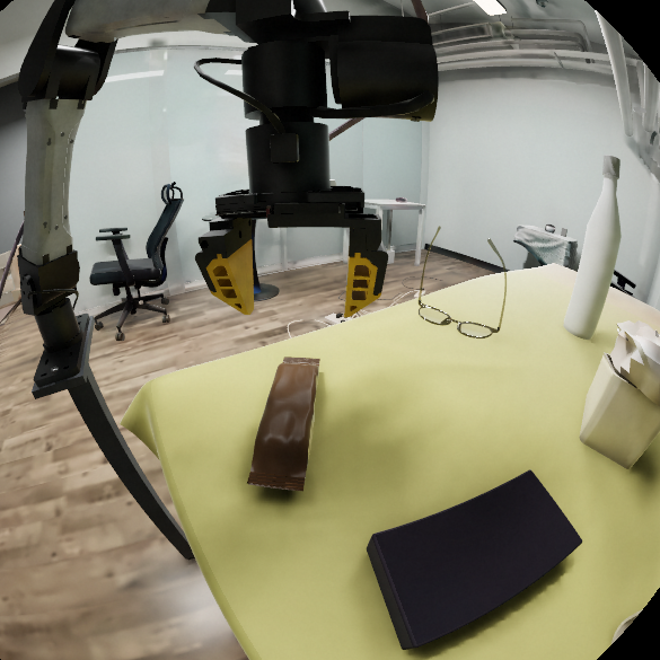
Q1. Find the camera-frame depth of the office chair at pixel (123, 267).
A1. Around 65.4 in.

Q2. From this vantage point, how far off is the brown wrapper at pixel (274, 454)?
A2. Looks like 8.2 in.

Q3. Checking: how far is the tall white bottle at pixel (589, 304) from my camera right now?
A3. The depth is 16.0 in.

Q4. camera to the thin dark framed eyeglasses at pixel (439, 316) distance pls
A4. I'd estimate 18.7 in.

